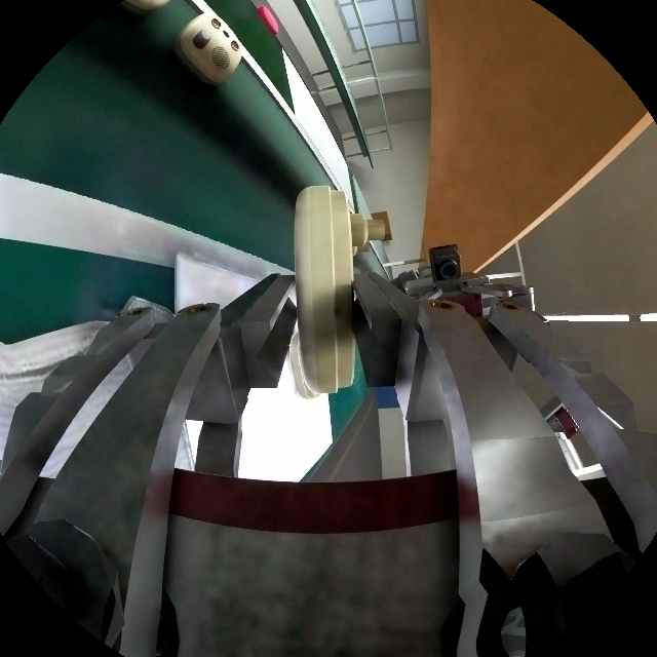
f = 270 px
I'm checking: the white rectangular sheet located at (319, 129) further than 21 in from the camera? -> Yes.
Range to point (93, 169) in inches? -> 4.5 in.
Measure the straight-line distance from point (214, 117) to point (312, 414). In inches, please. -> 18.4 in.
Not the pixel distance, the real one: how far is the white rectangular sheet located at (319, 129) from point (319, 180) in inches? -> 9.5 in.
